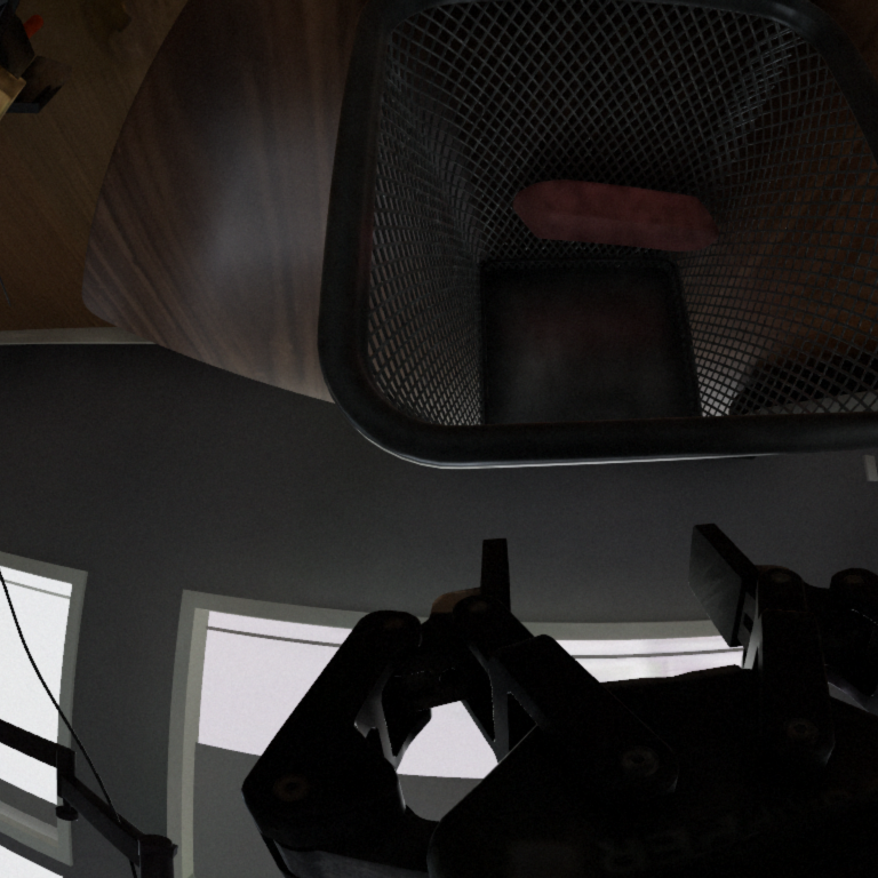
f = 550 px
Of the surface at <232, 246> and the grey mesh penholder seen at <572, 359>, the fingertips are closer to the grey mesh penholder seen at <572, 359>.
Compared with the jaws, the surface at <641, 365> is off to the right.
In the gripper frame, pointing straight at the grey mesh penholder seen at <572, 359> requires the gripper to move up.
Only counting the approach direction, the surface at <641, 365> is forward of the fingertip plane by 20 mm.
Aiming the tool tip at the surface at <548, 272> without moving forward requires 14 mm left and 87 mm up.
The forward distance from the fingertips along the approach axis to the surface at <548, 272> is 35 mm.
